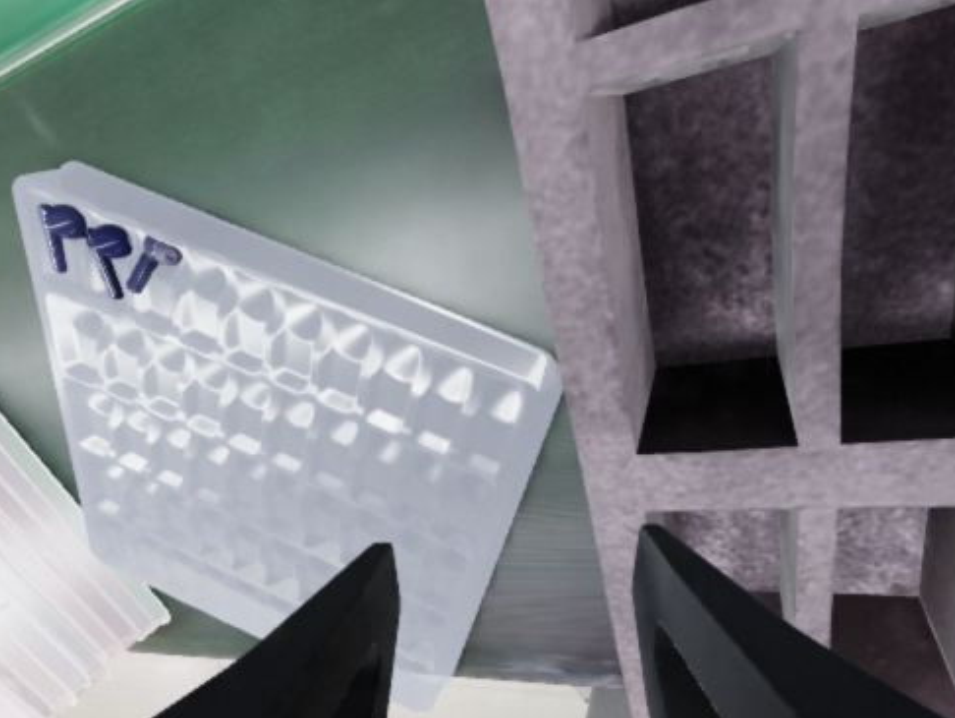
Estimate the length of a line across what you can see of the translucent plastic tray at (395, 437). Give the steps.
True span ~ 25.6 cm
Opposite edges: (49, 357), (504, 541)
Span in pixels = sqrt((504 - 49)**2 + (541 - 357)**2) = 491 px
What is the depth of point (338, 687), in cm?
6.3
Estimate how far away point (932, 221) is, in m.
0.167
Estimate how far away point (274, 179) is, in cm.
23.8
